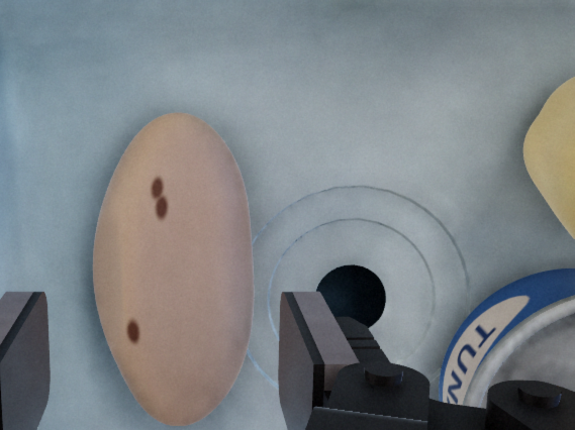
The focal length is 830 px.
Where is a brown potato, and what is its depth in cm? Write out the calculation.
Pixel: (197, 240)
Edge pixels: (166, 114), (179, 425)
Size in the image = √((179 − 166)² + (425 − 114)²) = 311 px
True size ≈ 7.1 cm
Distance from the camera = focal length × true size / size in the image = 830 × 7.1 / 311 = 18.9 cm
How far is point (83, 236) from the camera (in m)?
0.208
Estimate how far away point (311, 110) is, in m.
0.200
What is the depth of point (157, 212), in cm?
17.9
